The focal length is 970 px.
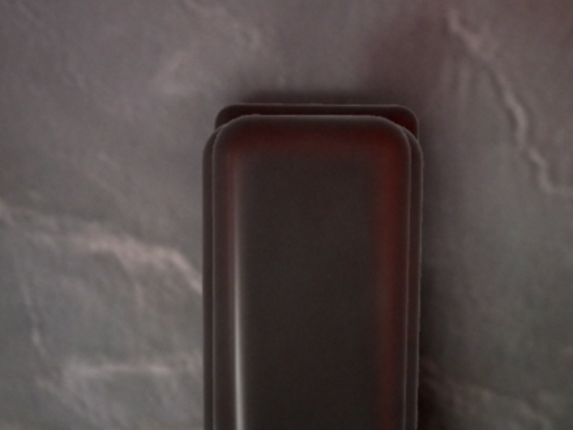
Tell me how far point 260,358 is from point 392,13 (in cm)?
5.8

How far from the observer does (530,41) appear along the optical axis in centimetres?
14.1

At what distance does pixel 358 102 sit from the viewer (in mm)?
144

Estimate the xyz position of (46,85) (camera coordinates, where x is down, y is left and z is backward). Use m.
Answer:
(-0.019, 0.036, -0.145)

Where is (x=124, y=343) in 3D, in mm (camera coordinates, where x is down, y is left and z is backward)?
(20, 25, -150)

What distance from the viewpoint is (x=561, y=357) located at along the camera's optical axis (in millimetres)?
147

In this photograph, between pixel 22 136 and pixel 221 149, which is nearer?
pixel 221 149

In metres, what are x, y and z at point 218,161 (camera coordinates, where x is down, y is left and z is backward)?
(-0.006, 0.008, -0.111)

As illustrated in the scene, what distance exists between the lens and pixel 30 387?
0.152m

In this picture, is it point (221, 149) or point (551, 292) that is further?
point (551, 292)

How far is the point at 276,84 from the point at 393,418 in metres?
0.055

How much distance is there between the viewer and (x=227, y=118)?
138mm

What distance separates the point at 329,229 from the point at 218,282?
0.015 meters

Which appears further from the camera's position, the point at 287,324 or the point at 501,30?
the point at 501,30

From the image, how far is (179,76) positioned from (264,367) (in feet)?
0.170

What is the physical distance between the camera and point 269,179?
10.9 centimetres

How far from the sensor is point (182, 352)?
15.0 centimetres

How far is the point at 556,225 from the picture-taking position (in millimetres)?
145

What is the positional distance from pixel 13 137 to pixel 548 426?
9.3cm

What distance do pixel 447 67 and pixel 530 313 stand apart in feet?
0.129

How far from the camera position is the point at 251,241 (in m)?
0.110
